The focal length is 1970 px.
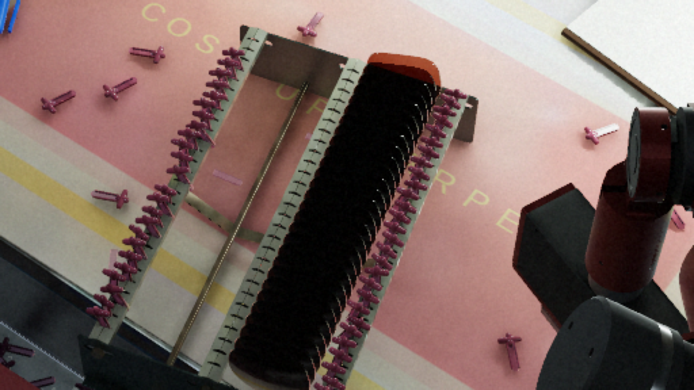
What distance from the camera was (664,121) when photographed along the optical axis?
1.166 metres

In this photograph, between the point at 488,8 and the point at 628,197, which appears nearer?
the point at 628,197

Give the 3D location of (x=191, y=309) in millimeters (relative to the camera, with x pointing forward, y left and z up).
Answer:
(1480, 117, -86)

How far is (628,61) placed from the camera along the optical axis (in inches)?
63.79

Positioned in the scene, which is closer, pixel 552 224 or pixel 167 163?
pixel 552 224

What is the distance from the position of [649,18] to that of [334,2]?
0.265 meters

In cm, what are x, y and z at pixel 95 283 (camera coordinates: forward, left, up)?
(149.0, 19.0, -6.7)

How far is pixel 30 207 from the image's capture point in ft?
5.012

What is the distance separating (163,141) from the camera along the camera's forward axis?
156.8 cm

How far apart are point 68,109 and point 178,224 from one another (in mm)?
144

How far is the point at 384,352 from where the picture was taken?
57.63 inches

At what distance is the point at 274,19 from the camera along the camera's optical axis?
1.644 m

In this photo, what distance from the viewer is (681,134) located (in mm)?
1179

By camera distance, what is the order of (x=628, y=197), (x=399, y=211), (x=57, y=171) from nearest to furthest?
(x=628, y=197) → (x=399, y=211) → (x=57, y=171)

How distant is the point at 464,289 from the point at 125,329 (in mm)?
259

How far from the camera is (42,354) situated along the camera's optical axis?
162.3 centimetres

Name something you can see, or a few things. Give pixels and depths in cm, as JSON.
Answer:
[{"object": "small peg", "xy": [611, 129], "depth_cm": 158.5}, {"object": "metal rack", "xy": [149, 373], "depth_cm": 140.4}]

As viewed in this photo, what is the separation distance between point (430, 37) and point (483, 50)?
0.046 meters
